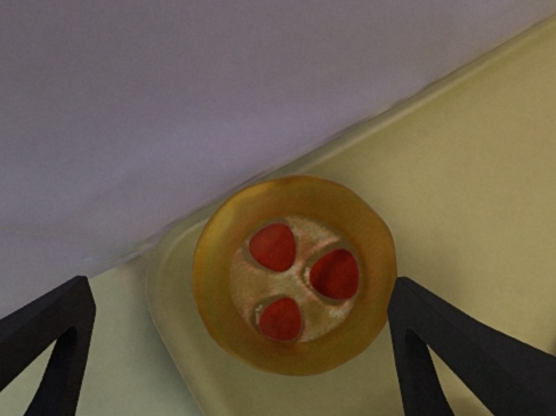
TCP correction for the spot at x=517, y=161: Right: 12.0 cm, up: 1.9 cm.
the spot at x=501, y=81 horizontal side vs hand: Right.
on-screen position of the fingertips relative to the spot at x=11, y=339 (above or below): Above.
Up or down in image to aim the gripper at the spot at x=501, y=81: Up.
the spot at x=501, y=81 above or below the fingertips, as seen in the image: Above.
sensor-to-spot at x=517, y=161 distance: 14.1 cm.
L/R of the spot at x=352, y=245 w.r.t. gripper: Right.
